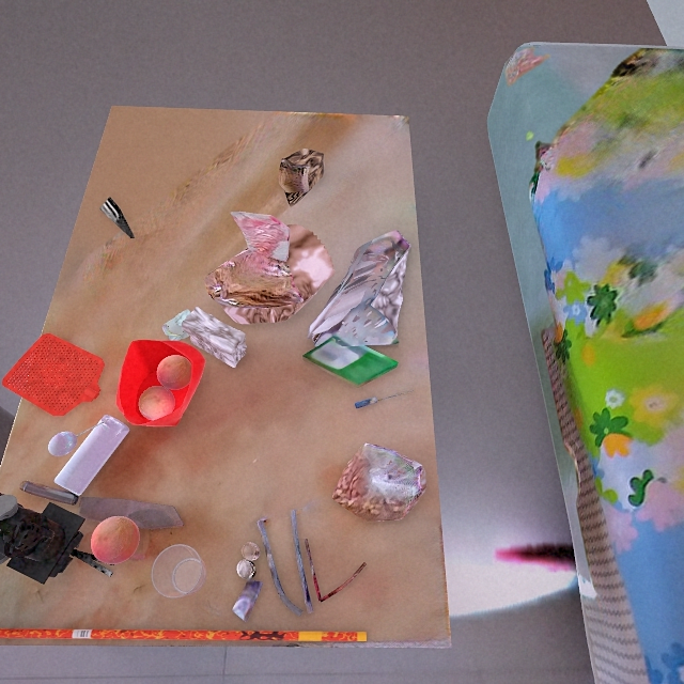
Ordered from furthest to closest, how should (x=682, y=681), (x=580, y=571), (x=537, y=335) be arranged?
(x=537, y=335) > (x=580, y=571) > (x=682, y=681)

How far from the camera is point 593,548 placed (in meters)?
1.158

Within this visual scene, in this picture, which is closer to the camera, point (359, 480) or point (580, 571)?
point (359, 480)

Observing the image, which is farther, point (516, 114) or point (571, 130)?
point (516, 114)

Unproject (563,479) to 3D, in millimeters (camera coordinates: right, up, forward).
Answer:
(545, -338, 1319)

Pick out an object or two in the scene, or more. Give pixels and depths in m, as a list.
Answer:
- pink peach (112, 544): 0.853 m
- white cylinder (80, 475): 0.925 m

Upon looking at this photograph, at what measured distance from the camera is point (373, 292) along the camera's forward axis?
1.157 meters

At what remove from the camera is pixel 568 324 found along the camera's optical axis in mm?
1305

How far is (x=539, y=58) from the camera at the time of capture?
1648mm

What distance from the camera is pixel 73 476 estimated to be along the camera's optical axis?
919 mm

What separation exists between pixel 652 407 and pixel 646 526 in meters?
0.243

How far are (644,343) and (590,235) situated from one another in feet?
1.016

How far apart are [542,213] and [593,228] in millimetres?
157

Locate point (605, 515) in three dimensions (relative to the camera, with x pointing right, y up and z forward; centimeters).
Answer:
(54.1, -35.7, 110.2)

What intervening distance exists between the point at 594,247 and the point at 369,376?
68.7 centimetres

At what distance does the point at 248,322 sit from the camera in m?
1.117

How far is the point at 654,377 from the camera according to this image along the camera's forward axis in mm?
1143

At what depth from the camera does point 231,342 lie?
3.298ft
